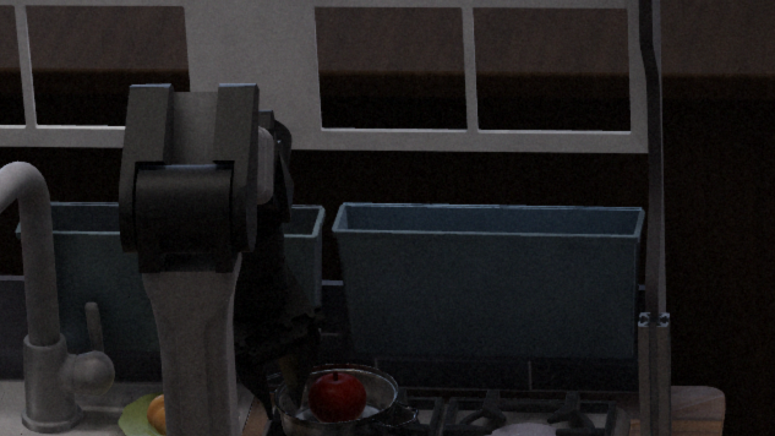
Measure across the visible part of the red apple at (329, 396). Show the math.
Actual size ≈ 4.8 cm
Opposite edges: (307, 396), (367, 396)
Size in pixels = 367 - 307 = 60 px
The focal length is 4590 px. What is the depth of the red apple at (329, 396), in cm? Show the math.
Depth = focal length * actual size / size in pixels = 4590 * 4.8 / 60 = 367.2 cm
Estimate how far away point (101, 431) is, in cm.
374.4
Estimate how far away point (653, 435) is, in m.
3.129
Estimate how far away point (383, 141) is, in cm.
366.5
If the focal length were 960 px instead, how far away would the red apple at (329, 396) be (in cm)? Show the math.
Depth = focal length * actual size / size in pixels = 960 * 4.8 / 60 = 76.8 cm
